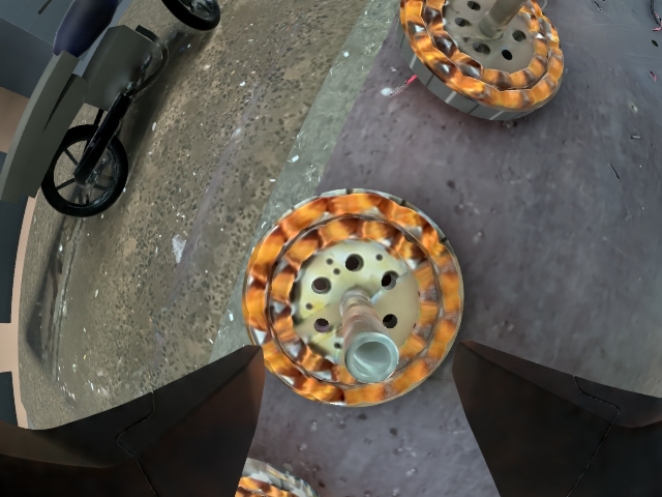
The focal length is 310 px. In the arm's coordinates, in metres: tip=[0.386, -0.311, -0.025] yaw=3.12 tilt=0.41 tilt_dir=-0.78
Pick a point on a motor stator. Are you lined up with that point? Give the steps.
Motor stator: at (339, 352)
Going straight down, the gripper lands at: (375, 347)
Offset right in the picture ≈ -0.030 m
Offset up in the picture ≈ -0.018 m
Picture right, in the arm's axes = (cos(yaw), sin(yaw)) = (cos(3.12), sin(3.12)) = (-1.000, 0.022)
Picture up, in the arm's axes = (-sin(yaw), cos(yaw)) = (-0.022, -1.000)
Move = offset right × picture right + offset up × picture up = -0.030 × (-1.000, 0.022) + (-0.018) × (-0.022, -1.000) = (0.030, 0.017) m
New position = tip + move = (0.386, -0.311) + (0.030, 0.017) = (0.416, -0.294) m
Length of the move = √(0.030² + 0.017²) = 0.034 m
Lined up (within 0.02 m)? 0.034 ≥ 0.02, so no
